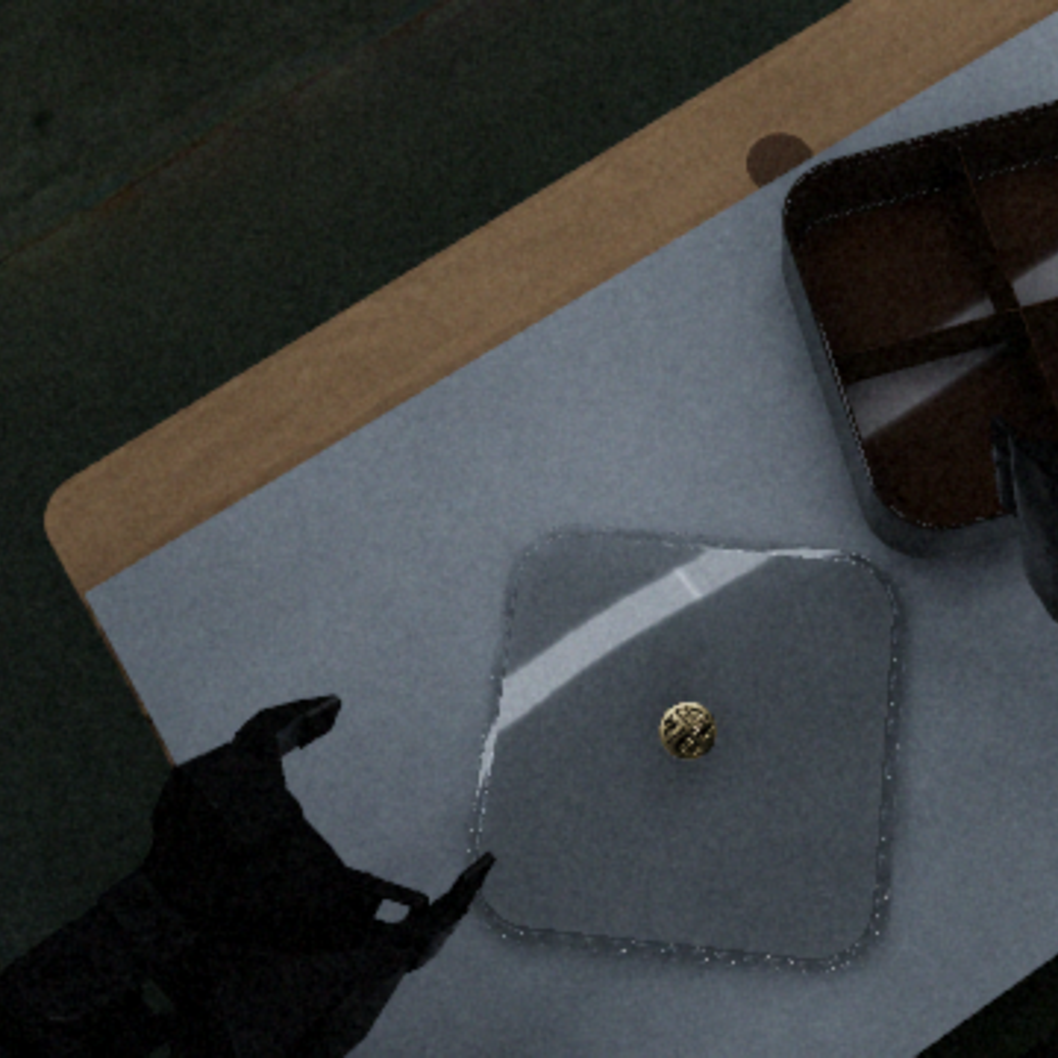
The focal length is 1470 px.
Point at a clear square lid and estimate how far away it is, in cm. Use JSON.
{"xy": [727, 683], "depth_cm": 89.5}
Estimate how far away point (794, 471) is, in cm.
94.7
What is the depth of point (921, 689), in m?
0.90
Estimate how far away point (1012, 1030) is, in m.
0.89
